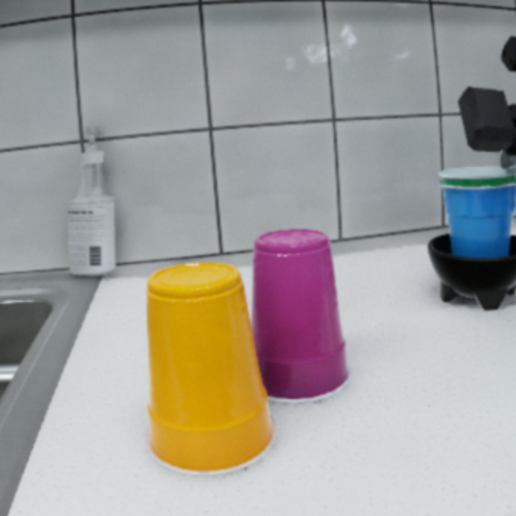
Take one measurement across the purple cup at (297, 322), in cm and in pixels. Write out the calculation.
True size ≈ 13.5 cm
Edge pixels: (281, 230), (311, 402)
Size in pixels = √((311 − 281)² + (402 − 230)²) = 175 px
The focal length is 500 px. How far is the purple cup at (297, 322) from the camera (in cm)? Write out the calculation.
Depth = focal length × true size / size in pixels = 500 × 13.5 / 175 = 38.6 cm
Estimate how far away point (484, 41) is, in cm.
81.5
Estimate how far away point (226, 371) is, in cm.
27.9
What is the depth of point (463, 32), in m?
0.808
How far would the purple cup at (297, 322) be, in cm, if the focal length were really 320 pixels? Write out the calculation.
Depth = focal length × true size / size in pixels = 320 × 13.5 / 175 = 24.7 cm
